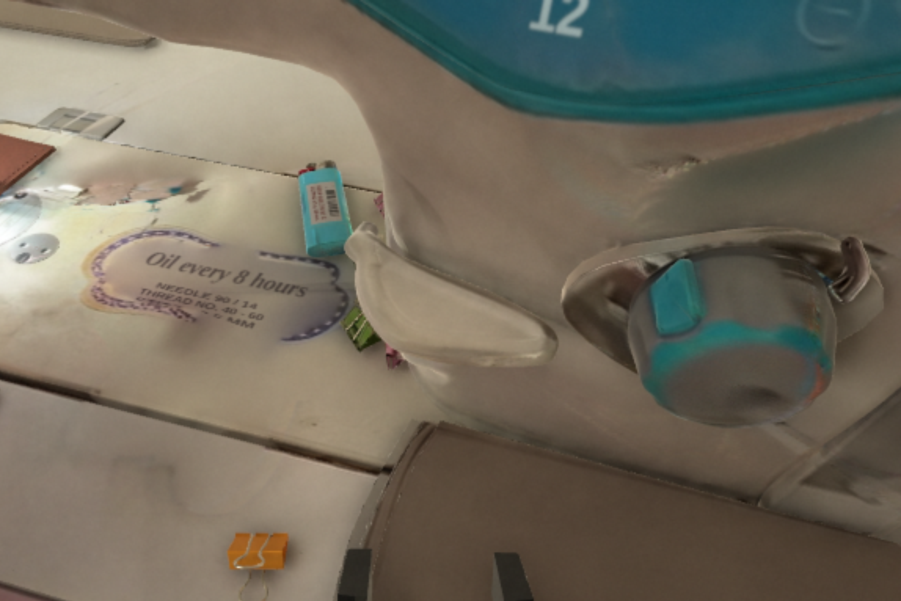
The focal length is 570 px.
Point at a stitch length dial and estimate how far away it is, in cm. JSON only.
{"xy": [746, 336], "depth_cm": 12.4}
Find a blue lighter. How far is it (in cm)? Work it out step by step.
Pixel: (316, 201)
Edges: (301, 211), (346, 206)
Size in the image = sqrt((346 - 301)^2 + (211 - 206)^2) = 45 px
Actual size: about 2.6 cm
Distance = focal length * actual size / size in the image = 570 * 2.6 / 45 = 32.9 cm
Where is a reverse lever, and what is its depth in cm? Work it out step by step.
Pixel: (423, 298)
Edges: (356, 271), (524, 365)
Size in the image = sqrt((524 - 356)^2 + (365 - 271)^2) = 193 px
Actual size: about 5.6 cm
Distance = focal length * actual size / size in the image = 570 * 5.6 / 193 = 16.5 cm
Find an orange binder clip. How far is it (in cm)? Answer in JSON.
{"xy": [273, 550], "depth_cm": 20.0}
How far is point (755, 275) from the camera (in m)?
0.128
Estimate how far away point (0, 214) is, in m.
0.324
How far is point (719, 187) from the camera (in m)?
0.121
